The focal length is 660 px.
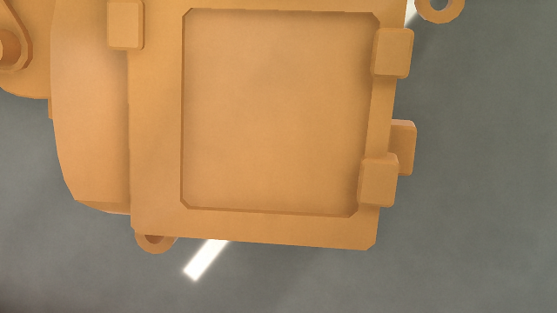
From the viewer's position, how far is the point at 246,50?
11.5 cm

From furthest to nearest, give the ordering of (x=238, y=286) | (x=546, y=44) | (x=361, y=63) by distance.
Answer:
(x=238, y=286), (x=546, y=44), (x=361, y=63)

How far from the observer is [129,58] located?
11.7 centimetres

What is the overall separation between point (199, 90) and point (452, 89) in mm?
72

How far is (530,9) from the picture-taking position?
6.09 inches

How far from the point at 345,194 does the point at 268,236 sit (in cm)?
1.6

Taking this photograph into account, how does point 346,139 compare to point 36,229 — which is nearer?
point 346,139

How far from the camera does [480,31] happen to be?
0.158 metres

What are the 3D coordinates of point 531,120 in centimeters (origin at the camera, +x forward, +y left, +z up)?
(15.9, -6.1, 0.9)

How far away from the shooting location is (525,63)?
6.19 inches

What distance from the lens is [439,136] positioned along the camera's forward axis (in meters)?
0.164

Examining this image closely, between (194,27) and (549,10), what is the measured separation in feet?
0.290

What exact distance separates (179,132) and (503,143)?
8.5 centimetres

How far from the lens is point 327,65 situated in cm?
11.4

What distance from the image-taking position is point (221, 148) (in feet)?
0.393

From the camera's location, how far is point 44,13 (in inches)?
6.17

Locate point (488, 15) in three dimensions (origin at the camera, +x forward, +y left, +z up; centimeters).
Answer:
(15.7, -5.0, 3.4)

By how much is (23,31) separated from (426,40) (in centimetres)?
9.7

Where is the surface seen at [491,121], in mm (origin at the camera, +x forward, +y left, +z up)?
(161, -52, 9)

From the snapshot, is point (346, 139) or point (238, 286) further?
point (238, 286)

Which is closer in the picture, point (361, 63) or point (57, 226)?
point (361, 63)

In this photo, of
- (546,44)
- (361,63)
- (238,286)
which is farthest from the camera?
(238,286)

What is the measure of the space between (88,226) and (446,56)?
10.8 centimetres
